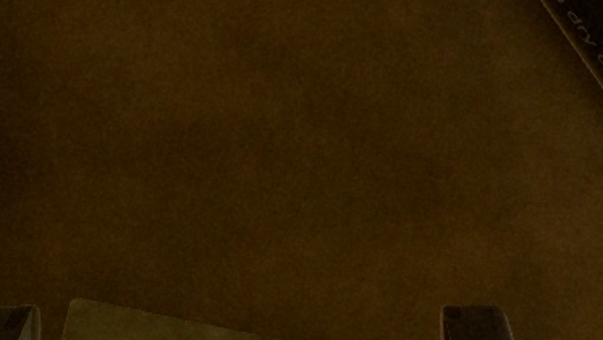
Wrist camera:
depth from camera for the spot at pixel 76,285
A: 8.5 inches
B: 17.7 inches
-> A
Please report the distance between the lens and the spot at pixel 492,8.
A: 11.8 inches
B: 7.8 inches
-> B
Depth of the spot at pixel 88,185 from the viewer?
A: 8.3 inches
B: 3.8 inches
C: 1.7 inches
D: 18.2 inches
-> A
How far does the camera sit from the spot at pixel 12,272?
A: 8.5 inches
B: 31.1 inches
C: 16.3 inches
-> A
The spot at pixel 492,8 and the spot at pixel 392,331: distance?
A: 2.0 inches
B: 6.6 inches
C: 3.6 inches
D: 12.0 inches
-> A
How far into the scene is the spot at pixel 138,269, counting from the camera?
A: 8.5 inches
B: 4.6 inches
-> A
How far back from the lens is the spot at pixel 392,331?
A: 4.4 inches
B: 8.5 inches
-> B
